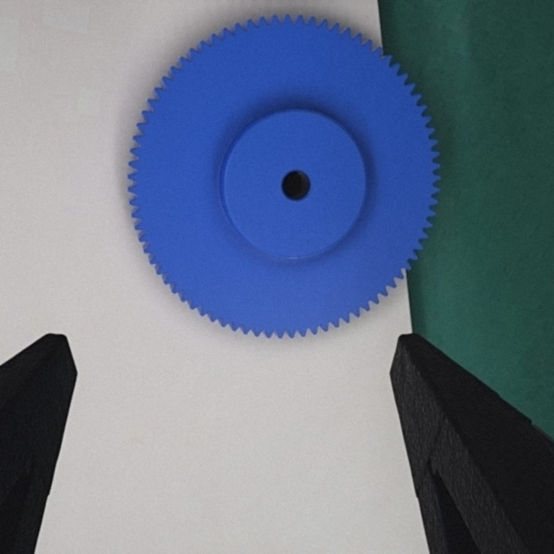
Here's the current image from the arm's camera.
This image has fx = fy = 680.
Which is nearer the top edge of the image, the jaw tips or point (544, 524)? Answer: the jaw tips
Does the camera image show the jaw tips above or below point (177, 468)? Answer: above
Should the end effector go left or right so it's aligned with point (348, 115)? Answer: right
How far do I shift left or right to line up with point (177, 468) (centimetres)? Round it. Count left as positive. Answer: +2
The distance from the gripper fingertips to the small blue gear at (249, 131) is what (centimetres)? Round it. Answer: 14
